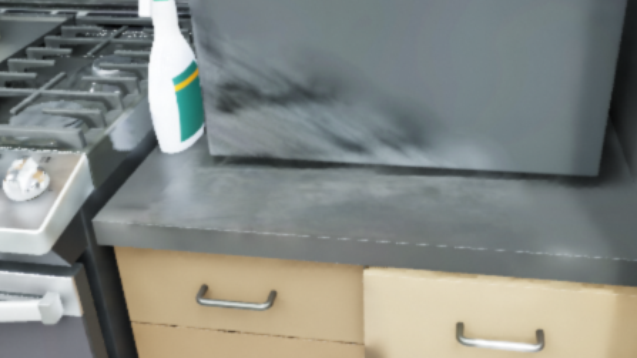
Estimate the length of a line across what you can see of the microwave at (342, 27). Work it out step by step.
Physical span ≈ 53.9 cm
Opposite edges: (191, 19), (619, 43)
Span in pixels = √((619 - 191)² + (43 - 19)²) = 429 px
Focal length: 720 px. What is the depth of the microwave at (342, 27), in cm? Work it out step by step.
Depth = focal length · physical span / span in pixels = 720 · 53.9 / 429 = 90.5 cm
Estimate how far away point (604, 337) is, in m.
0.870
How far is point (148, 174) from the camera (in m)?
1.029
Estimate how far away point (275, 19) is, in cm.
92.0
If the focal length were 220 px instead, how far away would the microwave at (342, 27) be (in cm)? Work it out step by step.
Depth = focal length · physical span / span in pixels = 220 · 53.9 / 429 = 27.6 cm
